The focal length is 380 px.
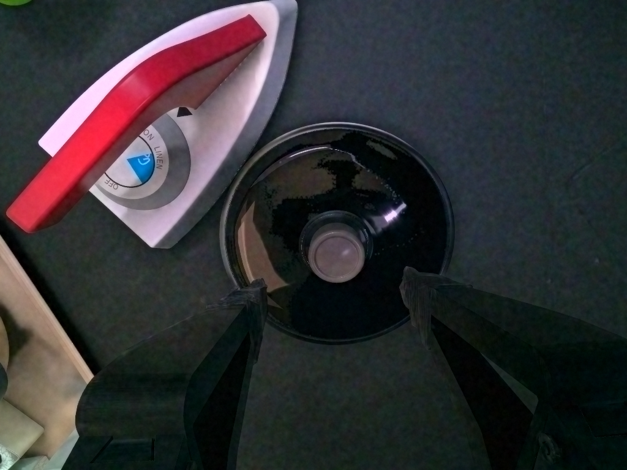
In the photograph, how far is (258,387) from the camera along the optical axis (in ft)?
0.755

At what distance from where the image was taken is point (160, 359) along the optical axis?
79 millimetres

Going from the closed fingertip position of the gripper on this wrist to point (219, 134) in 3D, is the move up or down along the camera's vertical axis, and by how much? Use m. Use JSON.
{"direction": "up", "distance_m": 0.062}

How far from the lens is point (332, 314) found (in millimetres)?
199

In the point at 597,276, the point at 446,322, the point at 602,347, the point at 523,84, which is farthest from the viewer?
the point at 597,276

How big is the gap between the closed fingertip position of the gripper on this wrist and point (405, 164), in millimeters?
70

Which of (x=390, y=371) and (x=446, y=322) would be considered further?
(x=390, y=371)

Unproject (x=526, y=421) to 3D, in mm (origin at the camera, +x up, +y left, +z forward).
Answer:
(-49, -56, 99)

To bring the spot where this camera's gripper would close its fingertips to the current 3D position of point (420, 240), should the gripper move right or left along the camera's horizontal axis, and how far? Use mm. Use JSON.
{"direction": "right", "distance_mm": 44}

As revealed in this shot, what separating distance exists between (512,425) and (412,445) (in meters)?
0.165

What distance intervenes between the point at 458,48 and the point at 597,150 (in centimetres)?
8.5

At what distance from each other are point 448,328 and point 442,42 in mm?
128

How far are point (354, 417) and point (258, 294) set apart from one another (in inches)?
5.88

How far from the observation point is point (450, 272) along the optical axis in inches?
8.04

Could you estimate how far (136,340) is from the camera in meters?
0.223

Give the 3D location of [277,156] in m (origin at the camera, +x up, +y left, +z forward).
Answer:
(0.037, 0.017, 0.178)

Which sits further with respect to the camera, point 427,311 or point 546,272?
point 546,272

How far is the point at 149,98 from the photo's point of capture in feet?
0.369

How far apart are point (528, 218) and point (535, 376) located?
0.143m

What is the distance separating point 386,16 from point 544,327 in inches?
5.81

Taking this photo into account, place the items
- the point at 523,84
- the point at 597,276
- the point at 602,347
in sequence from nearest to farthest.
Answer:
the point at 602,347, the point at 523,84, the point at 597,276

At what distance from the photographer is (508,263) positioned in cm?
20.2

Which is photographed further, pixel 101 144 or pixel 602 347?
pixel 101 144

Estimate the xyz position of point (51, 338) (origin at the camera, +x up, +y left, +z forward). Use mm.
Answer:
(-61, 154, 221)

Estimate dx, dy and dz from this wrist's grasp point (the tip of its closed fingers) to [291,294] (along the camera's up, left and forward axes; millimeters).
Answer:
(-13, 19, 48)

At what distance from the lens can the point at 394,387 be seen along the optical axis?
0.745ft

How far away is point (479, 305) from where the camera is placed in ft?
0.325
